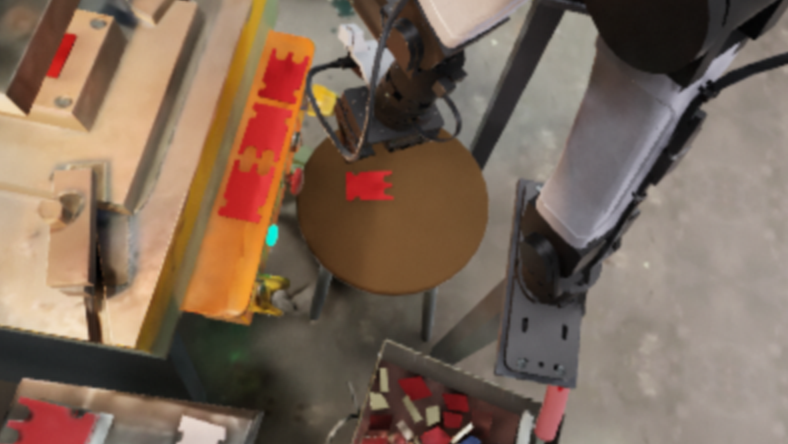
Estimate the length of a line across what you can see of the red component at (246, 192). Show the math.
Real span ≈ 7.3 cm
Edge pixels: (238, 219), (255, 164)
Span in the image = √((255 - 238)² + (219 - 164)²) = 58 px
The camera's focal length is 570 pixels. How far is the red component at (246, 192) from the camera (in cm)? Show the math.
Distance = focal length · real span / span in the image = 570 · 7.3 / 58 = 71.7 cm
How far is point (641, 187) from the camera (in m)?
0.38
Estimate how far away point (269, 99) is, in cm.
74.1
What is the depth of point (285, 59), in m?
0.77
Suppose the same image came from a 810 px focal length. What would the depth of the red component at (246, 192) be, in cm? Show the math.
Distance = focal length · real span / span in the image = 810 · 7.3 / 58 = 101.9 cm
